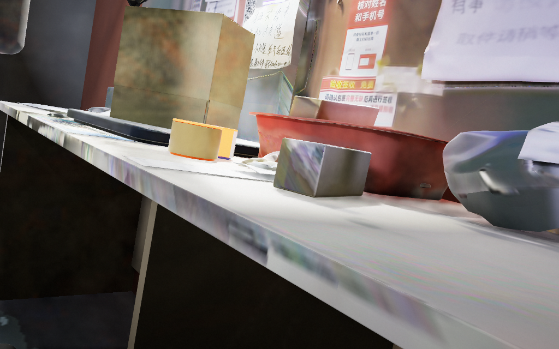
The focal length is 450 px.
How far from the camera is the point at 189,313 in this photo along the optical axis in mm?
583

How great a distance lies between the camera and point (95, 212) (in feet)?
6.03

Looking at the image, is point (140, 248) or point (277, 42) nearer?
point (277, 42)

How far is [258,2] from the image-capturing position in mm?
1282

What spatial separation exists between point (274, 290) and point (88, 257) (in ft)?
4.69

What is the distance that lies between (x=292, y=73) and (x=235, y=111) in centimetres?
24.7

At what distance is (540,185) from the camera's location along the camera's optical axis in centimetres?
47.7

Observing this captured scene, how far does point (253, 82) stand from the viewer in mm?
1274

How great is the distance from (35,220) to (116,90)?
953mm

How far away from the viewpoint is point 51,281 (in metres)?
1.78

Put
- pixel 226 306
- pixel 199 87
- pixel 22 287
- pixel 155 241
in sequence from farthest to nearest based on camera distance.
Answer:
pixel 22 287 > pixel 199 87 > pixel 226 306 > pixel 155 241

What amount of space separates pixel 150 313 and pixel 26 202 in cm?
137.6

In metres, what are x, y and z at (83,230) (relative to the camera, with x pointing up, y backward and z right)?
(-0.228, -1.820, -0.796)

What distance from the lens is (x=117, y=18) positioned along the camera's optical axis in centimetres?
249.2

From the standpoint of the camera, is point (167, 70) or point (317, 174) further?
point (167, 70)

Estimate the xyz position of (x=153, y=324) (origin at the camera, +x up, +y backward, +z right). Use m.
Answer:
(-0.186, -0.554, -0.156)

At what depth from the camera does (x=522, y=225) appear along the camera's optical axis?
51.5 cm
